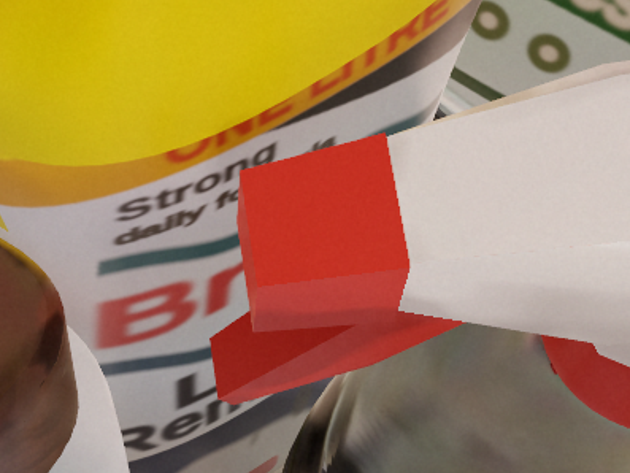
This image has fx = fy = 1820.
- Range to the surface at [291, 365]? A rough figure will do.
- 21cm
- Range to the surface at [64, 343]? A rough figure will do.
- 17cm
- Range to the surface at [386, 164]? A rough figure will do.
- 19cm
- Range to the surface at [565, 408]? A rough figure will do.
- 23cm
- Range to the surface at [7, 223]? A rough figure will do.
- 23cm
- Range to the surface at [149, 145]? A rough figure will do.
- 21cm
